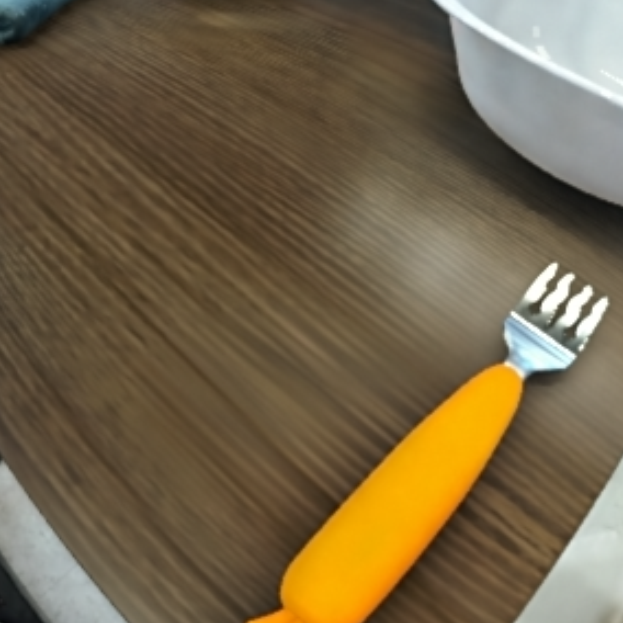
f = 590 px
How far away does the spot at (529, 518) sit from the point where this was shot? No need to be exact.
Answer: About 14 centimeters.
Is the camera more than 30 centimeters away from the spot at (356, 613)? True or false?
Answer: False.
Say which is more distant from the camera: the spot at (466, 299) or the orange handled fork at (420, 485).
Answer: The spot at (466, 299).
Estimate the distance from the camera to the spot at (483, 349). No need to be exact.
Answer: About 18 centimeters.
